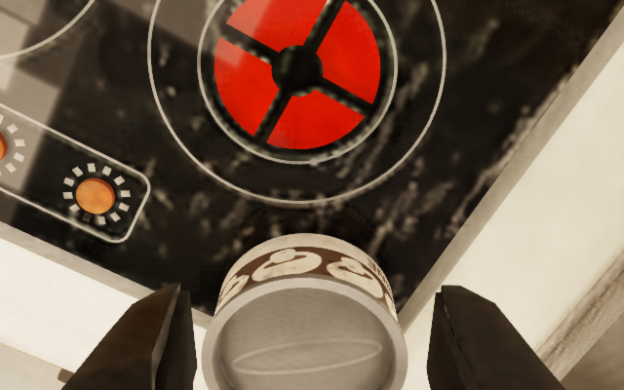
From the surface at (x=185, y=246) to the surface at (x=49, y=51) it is 76 mm.
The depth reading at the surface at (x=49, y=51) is 187 mm.
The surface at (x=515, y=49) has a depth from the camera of 186 mm.
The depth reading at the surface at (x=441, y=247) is 214 mm.
